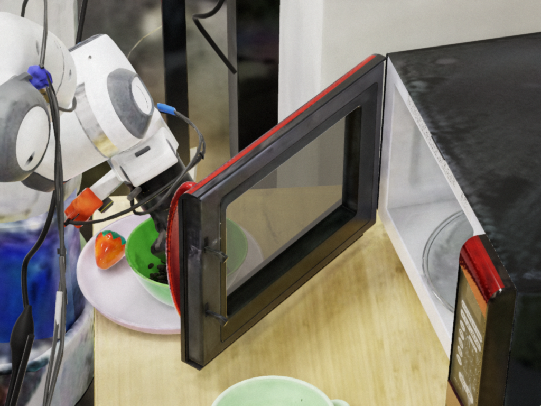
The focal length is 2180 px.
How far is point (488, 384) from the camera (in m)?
2.490
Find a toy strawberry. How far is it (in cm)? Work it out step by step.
Pixel: (115, 243)
Endpoints: (108, 268), (111, 230)
Size in pixels = sqrt((111 - 108)^2 + (268 - 230)^2) = 38 px
Actual size ≈ 5.1 cm
Distance from the camera = focal length * actual size / size in pixels = 2180 * 5.1 / 38 = 292.6 cm
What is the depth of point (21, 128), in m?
2.209
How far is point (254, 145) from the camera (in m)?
2.606
